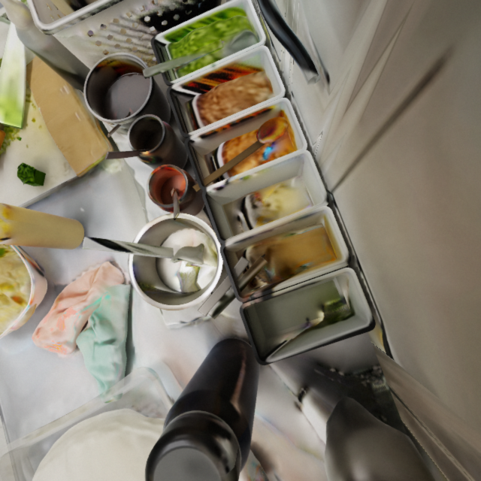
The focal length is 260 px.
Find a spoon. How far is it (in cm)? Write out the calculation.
Position in the image: (159, 68)
Edge pixels: (143, 74), (222, 44)
Apparent span = √((222 - 143)² + (74 - 44)²) = 85 px
Actual span ≈ 11.1 cm
Depth = focal length × actual span / apparent span = 260 × 11.1 / 85 = 34.0 cm
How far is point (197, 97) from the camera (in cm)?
36.5
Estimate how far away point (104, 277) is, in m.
0.421
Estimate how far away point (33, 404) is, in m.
0.440
